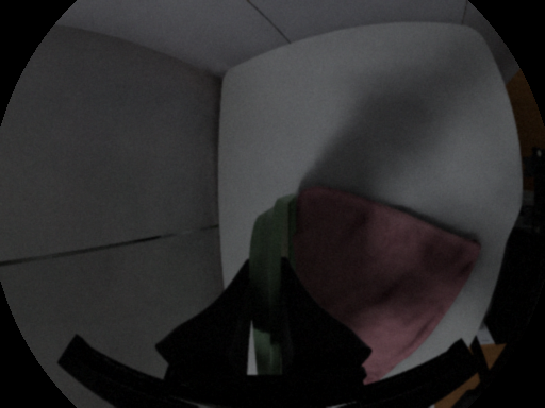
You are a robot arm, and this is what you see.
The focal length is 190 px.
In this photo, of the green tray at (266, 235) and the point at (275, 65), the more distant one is the point at (275, 65).
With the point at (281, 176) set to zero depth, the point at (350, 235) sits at -0.075 m.
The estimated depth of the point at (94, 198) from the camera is 0.226 m.
